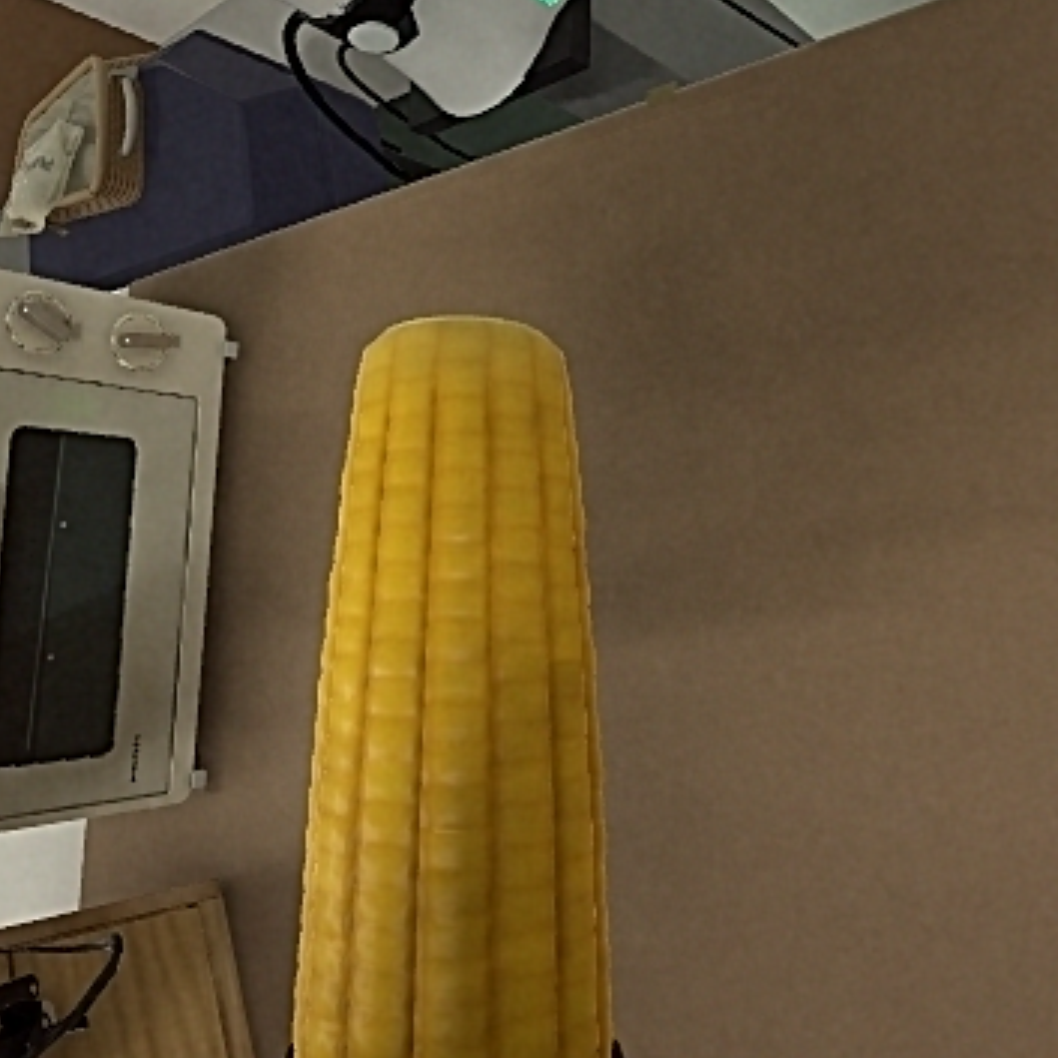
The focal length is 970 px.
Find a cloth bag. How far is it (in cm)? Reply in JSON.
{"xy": [31, 187], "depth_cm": 138.5}
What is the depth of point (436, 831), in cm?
13.8
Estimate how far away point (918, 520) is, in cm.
36.8
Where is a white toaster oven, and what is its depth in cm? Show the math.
Pixel: (79, 448)
Edge pixels: (15, 830), (57, 282)
Size in pixels = √((57 − 15)² + (830 − 282)²) = 550 px
True size ≈ 35.8 cm
Depth = focal length × true size ÷ size in pixels = 970 × 35.8 ÷ 550 = 63.1 cm
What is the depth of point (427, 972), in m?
0.135
